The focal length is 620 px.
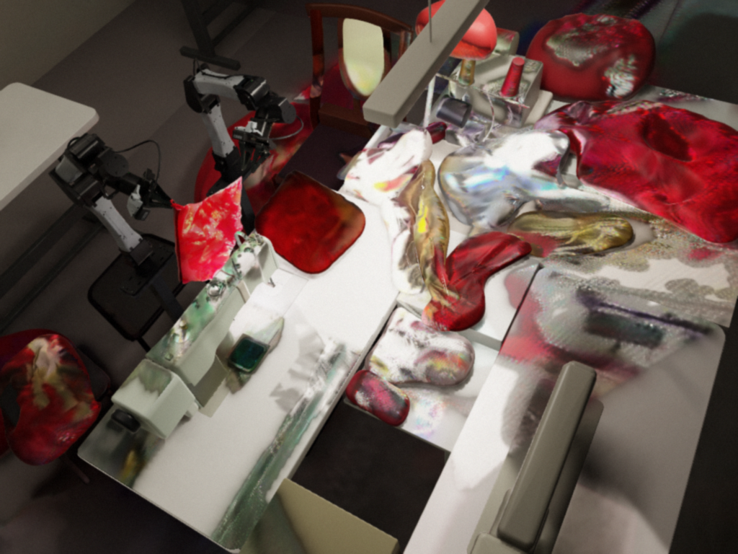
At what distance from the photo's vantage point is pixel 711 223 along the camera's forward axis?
1842 mm

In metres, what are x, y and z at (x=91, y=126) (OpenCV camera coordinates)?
(-1.154, -0.624, 2.568)

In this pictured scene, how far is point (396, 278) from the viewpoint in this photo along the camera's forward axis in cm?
190.8

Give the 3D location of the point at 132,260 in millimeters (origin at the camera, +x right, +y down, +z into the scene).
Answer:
(-731, -52, 1916)

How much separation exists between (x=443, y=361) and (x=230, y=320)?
2.006ft

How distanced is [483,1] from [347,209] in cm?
87.6

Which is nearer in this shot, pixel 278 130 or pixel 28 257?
pixel 28 257

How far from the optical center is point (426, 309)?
1822 mm

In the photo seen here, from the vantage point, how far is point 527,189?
2079 mm

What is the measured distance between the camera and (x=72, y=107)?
2.607 meters

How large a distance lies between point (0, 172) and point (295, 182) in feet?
3.990

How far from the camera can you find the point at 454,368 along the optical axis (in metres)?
1.749

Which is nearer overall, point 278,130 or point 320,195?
point 320,195

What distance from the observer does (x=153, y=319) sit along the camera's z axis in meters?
2.376

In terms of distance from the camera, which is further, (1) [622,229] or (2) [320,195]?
(2) [320,195]

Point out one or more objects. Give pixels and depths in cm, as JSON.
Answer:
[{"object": "sewing machine", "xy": [194, 353], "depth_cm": 160.8}, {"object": "red fabric", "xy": [212, 216], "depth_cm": 175.3}]

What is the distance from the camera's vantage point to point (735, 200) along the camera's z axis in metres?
1.878

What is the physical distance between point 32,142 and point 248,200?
0.950 meters
